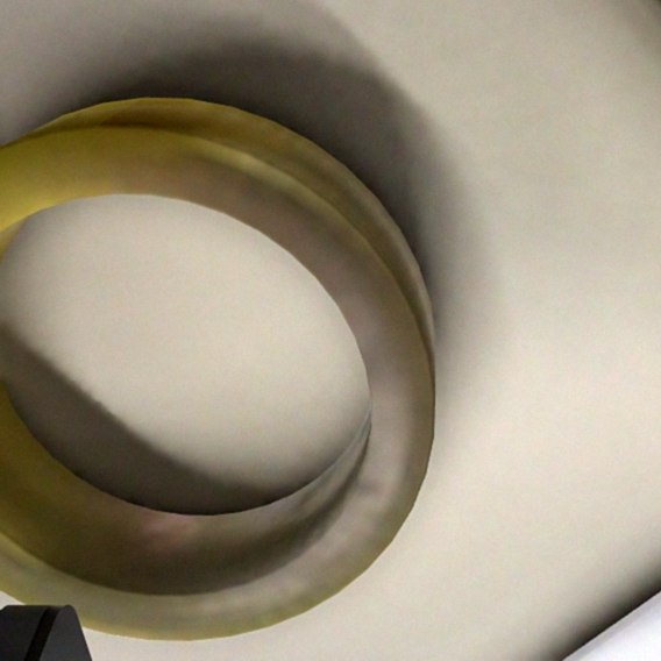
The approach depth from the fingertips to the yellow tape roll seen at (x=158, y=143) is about 0.052 m.
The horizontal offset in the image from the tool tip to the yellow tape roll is 0.040 m to the left.
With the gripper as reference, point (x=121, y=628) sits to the left.
